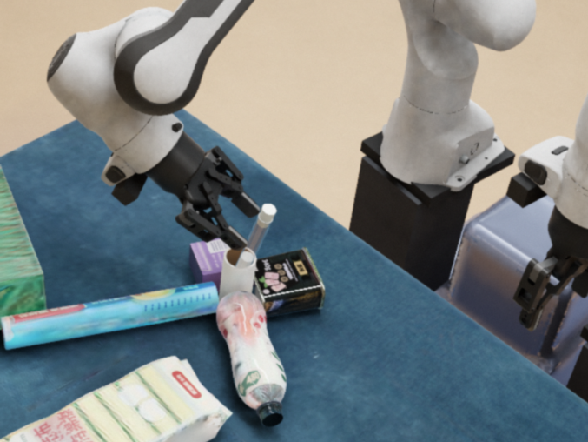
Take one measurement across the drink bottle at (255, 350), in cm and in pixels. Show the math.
Actual span ≈ 5.9 cm
Endpoints: (231, 359), (272, 345)
Span in the image = √((272 − 231)² + (359 − 345)²) = 43 px
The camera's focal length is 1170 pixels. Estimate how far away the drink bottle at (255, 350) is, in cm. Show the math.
Distance from the camera = focal length × actual span ÷ span in the image = 1170 × 5.9 ÷ 43 = 160.5 cm
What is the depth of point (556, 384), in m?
1.673
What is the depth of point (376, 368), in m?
1.654
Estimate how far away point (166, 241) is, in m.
1.784
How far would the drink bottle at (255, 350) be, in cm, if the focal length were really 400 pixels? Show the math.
Distance from the camera = focal length × actual span ÷ span in the image = 400 × 5.9 ÷ 43 = 54.9 cm
